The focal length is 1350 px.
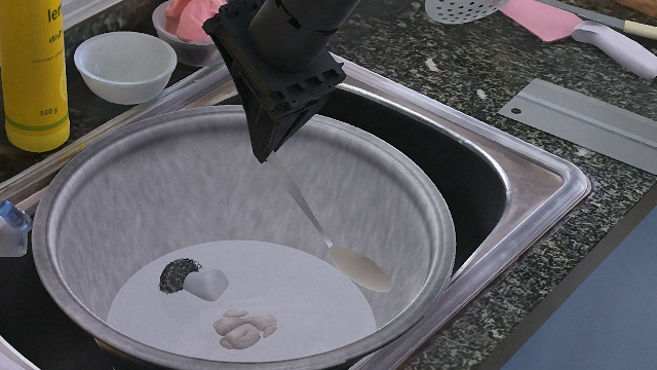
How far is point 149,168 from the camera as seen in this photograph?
1.239 m

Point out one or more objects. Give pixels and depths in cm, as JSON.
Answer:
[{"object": "small white bowl", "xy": [145, 57], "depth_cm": 131.8}, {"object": "metal cleaver", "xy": [578, 122], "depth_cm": 131.1}, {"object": "scrubber", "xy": [181, 271], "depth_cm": 123.5}, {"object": "slotted steel skimmer", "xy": [431, 3], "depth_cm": 148.8}, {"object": "spoon", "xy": [372, 279], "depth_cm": 108.3}]

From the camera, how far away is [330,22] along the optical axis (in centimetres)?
98.8

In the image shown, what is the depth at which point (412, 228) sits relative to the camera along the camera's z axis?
118.6 centimetres

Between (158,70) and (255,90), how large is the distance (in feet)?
0.973

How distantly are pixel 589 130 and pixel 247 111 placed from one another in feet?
1.254

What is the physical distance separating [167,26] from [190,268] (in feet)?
0.840

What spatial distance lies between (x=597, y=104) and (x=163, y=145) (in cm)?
43.5

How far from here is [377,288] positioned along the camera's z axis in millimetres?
1091

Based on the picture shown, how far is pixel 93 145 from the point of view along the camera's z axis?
1.200 m

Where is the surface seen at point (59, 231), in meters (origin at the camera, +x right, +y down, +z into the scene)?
(-0.226, 0.039, 1.127)

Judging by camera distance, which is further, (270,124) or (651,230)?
(651,230)

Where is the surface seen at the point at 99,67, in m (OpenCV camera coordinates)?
(-0.223, -0.114, 1.307)

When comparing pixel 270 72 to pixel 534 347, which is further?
pixel 534 347

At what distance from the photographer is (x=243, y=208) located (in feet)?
4.218

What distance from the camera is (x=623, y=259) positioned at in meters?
1.367

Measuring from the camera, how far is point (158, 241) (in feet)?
4.138

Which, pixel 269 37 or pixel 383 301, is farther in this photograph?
pixel 383 301
